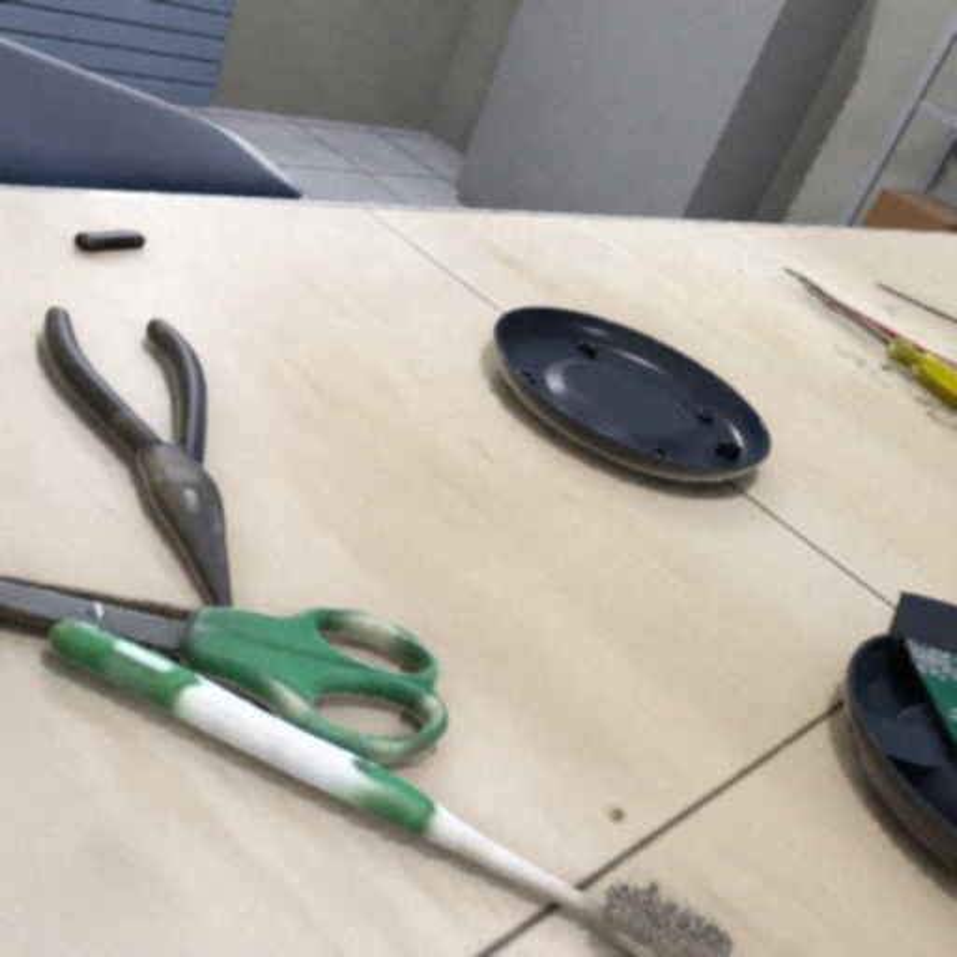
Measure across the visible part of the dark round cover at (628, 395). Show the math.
Physical size ≈ 15.0 cm
Edges: (493, 328), (762, 462)
Size in pixels = √((762 − 493)² + (462 − 328)²) = 301 px
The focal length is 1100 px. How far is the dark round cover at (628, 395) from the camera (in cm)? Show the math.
Depth = focal length × physical size ÷ size in pixels = 1100 × 15.0 ÷ 301 = 54.8 cm
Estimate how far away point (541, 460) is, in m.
0.479
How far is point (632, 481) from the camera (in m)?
0.495
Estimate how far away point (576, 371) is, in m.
0.563
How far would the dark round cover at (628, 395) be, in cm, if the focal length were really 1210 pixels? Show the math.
Depth = focal length × physical size ÷ size in pixels = 1210 × 15.0 ÷ 301 = 60.3 cm
